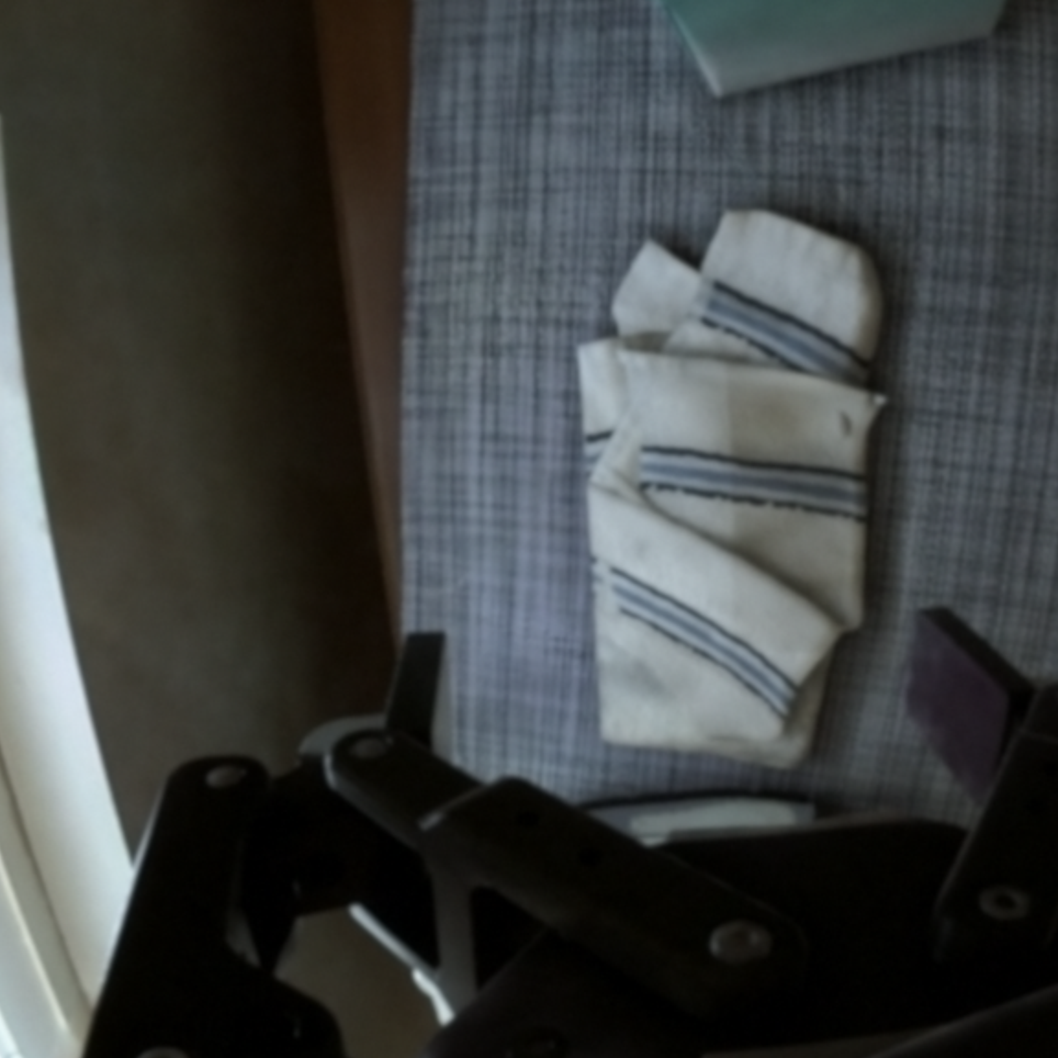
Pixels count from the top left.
the white towel located at (730, 531) breadth ... 10.5cm.
viewer distance to the white towel located at (730, 531) ... 32.3cm.
